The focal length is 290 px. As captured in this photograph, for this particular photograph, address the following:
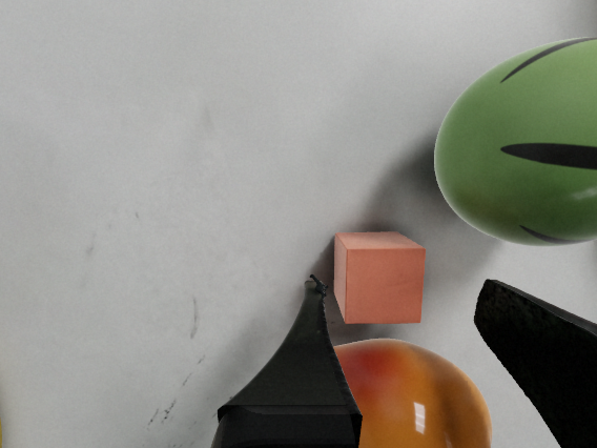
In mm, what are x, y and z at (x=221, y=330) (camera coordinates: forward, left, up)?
(169, 45, -61)

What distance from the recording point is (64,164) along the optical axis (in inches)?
5.82

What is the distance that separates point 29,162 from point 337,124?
0.163 m

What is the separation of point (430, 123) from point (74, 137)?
0.608ft

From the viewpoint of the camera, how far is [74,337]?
165 millimetres

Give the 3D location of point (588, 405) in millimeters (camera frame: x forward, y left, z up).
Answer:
(79, -74, -47)

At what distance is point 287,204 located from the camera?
0.157 meters

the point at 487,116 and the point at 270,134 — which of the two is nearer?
the point at 487,116

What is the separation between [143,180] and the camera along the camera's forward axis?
0.496 feet

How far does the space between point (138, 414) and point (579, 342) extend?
0.702ft

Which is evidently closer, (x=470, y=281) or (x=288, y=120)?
(x=288, y=120)

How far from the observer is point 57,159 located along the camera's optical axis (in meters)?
0.147

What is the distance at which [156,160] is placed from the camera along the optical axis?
0.491 feet

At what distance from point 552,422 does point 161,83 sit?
0.201m

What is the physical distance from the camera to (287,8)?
140 mm

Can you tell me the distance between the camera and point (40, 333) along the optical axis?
0.164 metres

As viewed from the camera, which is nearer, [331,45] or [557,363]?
[557,363]

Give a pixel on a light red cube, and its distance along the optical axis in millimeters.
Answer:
(378, 275), 129 millimeters
